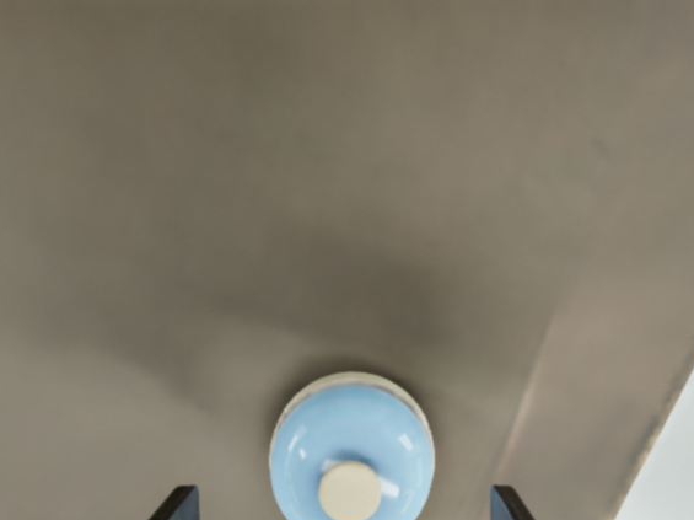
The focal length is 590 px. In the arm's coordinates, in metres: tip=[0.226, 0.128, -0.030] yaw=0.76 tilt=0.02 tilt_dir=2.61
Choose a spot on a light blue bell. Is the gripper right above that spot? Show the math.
Light blue bell: pixel (369, 424)
Where the gripper would land: (348, 490)
Error right in the image ≈ 0.007 m
Error up in the image ≈ 0.020 m
Image right, in the arm's axes = (cos(yaw), sin(yaw)) = (cos(0.76), sin(0.76)) = (0.725, 0.689)
Image up, in the arm's axes = (-sin(yaw), cos(yaw)) = (-0.689, 0.725)
Move = error right * image right + error up * image up = 0.007 * (0.725, 0.689) + 0.020 * (-0.689, 0.725) = (-0.009, 0.019) m
Goal = tip + move = (0.226, 0.128) + (-0.009, 0.019) = (0.217, 0.147) m
Distance to move = sqrt((-0.009)^2 + 0.019^2) = 0.021 m
Lined up (within 0.02 m)? 0.021 >= 0.02, so no
